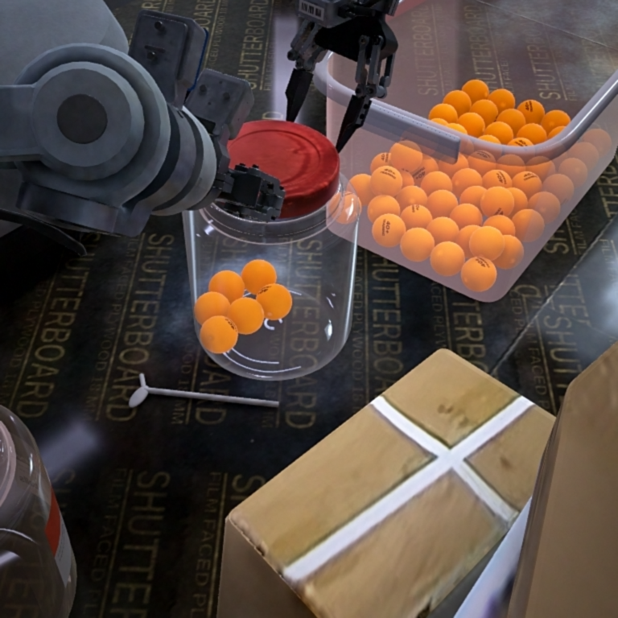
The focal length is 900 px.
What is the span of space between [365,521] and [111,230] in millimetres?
257

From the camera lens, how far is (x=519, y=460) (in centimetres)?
64.6

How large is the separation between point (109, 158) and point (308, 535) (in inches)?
10.96

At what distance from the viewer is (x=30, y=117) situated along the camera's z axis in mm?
478

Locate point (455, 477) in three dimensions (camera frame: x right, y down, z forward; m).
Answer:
(0.103, 0.119, 0.633)

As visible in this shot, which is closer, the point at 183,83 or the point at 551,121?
the point at 183,83

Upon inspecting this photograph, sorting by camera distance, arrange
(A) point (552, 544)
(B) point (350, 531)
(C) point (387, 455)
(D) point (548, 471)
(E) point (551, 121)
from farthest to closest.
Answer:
(E) point (551, 121) > (C) point (387, 455) > (B) point (350, 531) > (D) point (548, 471) > (A) point (552, 544)

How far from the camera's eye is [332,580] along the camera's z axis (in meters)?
0.576

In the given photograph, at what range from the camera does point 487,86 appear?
1.325 m

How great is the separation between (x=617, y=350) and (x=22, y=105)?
32.6cm

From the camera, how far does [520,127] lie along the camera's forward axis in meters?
1.263

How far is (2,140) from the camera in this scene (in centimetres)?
47.8

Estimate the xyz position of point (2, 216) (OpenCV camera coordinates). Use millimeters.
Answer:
(-162, -49, 475)

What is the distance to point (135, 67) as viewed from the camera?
1.650ft

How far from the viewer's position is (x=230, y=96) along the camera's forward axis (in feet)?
2.213

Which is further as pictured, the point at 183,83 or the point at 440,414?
the point at 440,414

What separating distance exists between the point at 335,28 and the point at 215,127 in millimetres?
247
